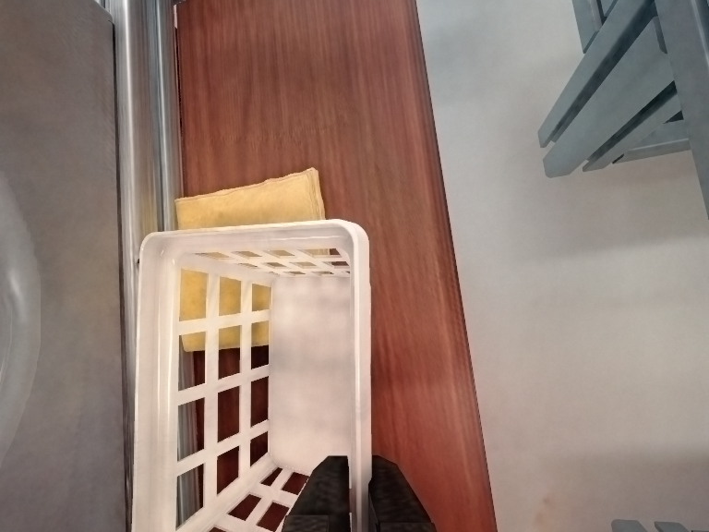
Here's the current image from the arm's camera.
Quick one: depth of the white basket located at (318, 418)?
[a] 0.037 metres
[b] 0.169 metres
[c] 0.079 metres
b
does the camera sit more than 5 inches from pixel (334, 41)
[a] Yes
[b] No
a
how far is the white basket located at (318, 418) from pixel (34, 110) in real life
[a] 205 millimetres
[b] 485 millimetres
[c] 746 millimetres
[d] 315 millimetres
a
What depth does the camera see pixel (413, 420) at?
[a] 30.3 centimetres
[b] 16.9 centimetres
b
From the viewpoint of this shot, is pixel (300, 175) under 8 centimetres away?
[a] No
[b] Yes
a
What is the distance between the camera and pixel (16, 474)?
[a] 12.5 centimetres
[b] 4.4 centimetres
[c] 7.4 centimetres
a
